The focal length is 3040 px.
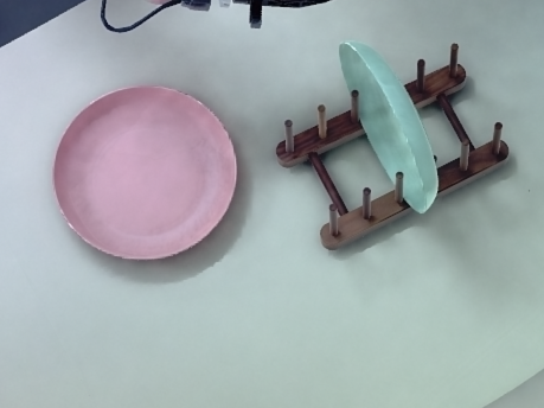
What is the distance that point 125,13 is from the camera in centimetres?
322.0

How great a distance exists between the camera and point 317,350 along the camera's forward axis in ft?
10.149

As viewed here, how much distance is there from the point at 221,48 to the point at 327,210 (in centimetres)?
21.3

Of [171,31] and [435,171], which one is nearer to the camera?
[435,171]

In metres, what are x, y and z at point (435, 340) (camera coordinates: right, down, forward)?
(0.166, 0.139, 3.093)

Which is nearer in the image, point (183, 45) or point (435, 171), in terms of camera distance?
point (435, 171)

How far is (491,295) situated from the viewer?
122.29 inches

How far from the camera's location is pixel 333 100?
3181 millimetres

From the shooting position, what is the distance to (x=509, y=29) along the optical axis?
10.500 feet

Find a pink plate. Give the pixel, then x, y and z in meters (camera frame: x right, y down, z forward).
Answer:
(146, 159), at (-0.131, -0.046, 3.160)

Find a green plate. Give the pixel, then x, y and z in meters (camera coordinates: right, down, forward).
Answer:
(404, 126), at (0.129, -0.076, 2.963)

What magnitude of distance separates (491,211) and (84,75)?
0.452 metres

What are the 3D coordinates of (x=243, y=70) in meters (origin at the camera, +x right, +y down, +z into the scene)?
(-0.030, -0.140, 3.195)

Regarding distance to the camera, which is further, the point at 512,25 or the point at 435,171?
the point at 512,25

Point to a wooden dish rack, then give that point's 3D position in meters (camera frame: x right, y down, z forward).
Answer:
[362, 218], at (0.092, 0.015, 3.118)

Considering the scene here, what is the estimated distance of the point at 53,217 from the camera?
3148 millimetres

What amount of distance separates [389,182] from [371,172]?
0.83 inches

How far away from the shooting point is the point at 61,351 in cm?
310.1

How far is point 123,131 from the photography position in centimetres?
317.1

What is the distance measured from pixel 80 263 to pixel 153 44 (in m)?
0.253
